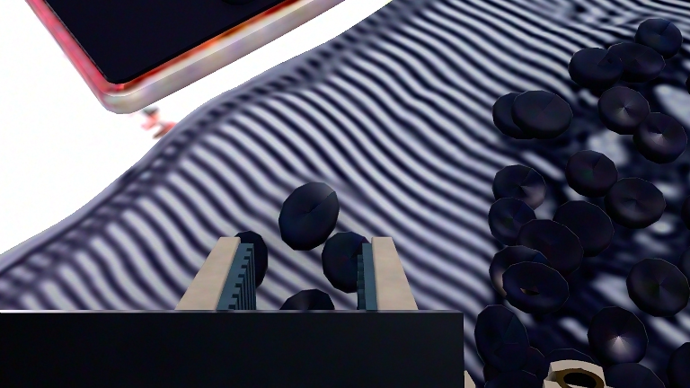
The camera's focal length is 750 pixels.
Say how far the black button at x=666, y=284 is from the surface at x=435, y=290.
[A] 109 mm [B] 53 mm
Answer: B
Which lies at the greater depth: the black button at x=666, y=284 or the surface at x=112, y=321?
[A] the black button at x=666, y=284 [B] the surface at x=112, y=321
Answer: A
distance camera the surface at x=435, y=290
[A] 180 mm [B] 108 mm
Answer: A
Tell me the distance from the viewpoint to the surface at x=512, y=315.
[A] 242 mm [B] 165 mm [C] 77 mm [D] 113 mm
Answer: B
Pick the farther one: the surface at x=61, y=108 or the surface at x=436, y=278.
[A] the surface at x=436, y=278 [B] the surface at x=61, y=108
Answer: B
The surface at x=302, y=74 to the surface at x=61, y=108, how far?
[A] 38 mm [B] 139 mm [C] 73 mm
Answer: C
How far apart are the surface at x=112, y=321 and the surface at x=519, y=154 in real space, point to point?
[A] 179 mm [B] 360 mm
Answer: A
